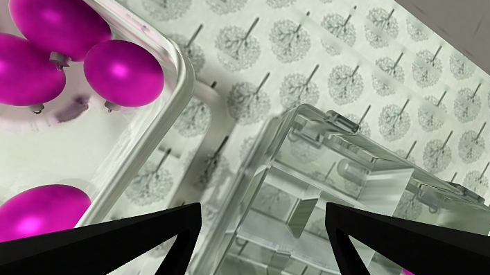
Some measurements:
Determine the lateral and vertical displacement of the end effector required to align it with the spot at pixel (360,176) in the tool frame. It's 127 millimeters right and 30 millimeters down in the gripper's frame.
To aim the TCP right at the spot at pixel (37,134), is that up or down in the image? I'd say up.
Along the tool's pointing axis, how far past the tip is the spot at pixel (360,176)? 134 millimeters.
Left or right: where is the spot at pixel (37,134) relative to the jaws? It's left for the spot at pixel (37,134).
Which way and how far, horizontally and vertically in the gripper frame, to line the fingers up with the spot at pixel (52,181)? Aligning the claw with the spot at pixel (52,181) in the gripper frame takes 211 millimeters left and 12 millimeters down.
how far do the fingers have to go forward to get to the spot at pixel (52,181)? I'd say 76 millimeters.
